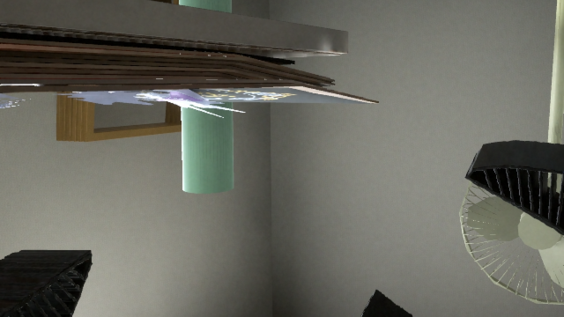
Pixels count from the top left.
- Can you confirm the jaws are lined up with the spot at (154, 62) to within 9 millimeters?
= nope
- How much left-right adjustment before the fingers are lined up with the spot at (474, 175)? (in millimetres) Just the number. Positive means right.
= +151
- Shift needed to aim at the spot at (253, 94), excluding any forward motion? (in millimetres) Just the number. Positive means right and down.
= (+29, +8)
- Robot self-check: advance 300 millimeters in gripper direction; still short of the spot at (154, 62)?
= nope
